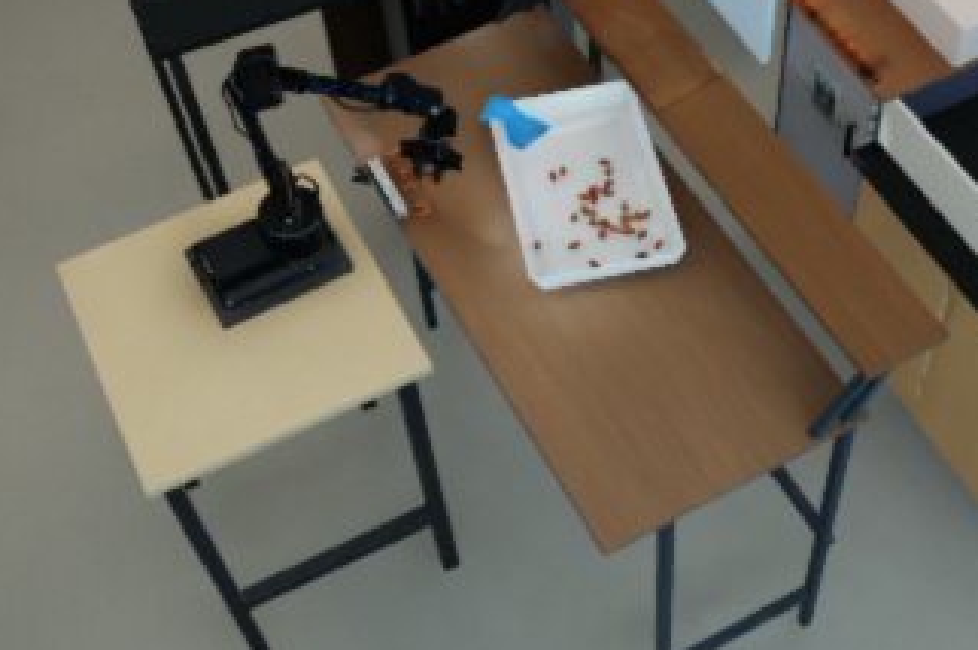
Prompt: What's the actual width of the white tray (feet)? Format: JSON
Response: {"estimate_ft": 0.8}

